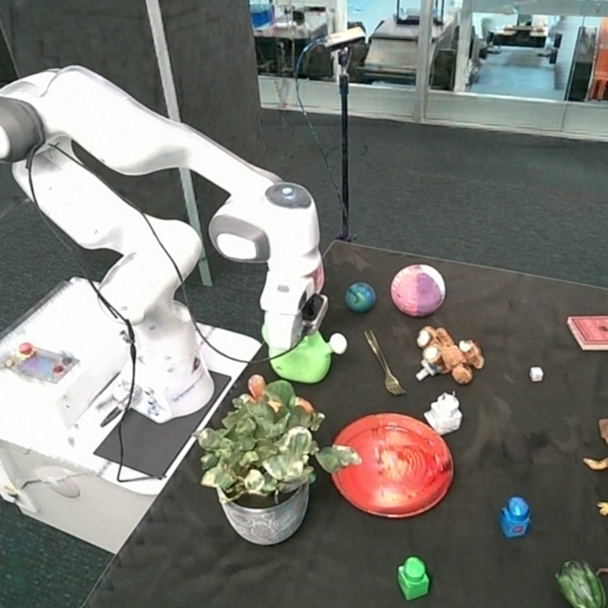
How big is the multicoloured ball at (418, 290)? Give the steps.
True size ≈ 10.9 cm
Opposite edges: (391, 290), (444, 290)
Size in the image = 444 - 391 = 53 px
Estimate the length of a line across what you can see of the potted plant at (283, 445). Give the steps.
True size ≈ 17.9 cm
Opposite edges: (221, 502), (320, 413)
Size in the image = sqrt((320 - 221)^2 + (502 - 413)^2) = 133 px
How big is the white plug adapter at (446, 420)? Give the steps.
True size ≈ 5.6 cm
Opposite edges: (438, 401), (451, 431)
Size in the image = sqrt((451 - 438)^2 + (431 - 401)^2) = 33 px
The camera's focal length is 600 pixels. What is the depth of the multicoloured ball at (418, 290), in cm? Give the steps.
Depth = focal length * true size / size in the image = 600 * 10.9 / 53 = 123.4 cm
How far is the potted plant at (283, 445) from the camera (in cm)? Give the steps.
Depth = focal length * true size / size in the image = 600 * 17.9 / 133 = 80.8 cm
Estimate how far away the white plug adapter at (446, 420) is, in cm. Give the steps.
Depth = focal length * true size / size in the image = 600 * 5.6 / 33 = 101.8 cm
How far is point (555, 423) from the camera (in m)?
1.036
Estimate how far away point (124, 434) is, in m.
1.243
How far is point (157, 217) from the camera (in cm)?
222.8
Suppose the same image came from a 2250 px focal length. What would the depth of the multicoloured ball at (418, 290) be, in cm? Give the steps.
Depth = focal length * true size / size in the image = 2250 * 10.9 / 53 = 462.7 cm
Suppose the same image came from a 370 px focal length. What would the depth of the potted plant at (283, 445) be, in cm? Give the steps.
Depth = focal length * true size / size in the image = 370 * 17.9 / 133 = 49.8 cm
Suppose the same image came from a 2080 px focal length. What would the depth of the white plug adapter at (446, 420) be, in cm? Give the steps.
Depth = focal length * true size / size in the image = 2080 * 5.6 / 33 = 353.0 cm
